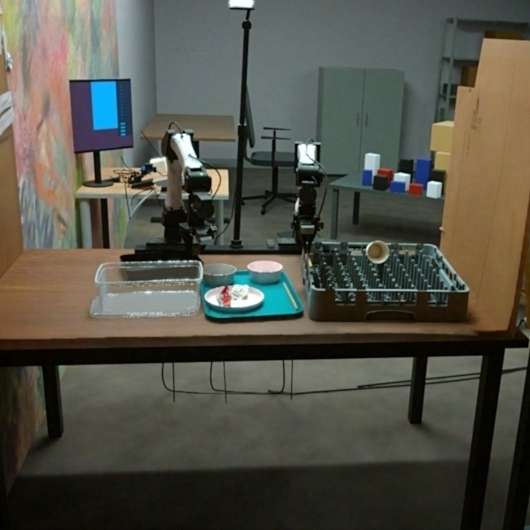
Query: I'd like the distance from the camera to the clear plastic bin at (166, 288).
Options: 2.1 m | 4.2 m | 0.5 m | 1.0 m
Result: 2.1 m
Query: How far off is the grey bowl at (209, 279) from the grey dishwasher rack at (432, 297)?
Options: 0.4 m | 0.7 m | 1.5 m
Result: 0.7 m
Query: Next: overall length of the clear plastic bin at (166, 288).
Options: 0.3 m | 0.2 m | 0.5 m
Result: 0.3 m
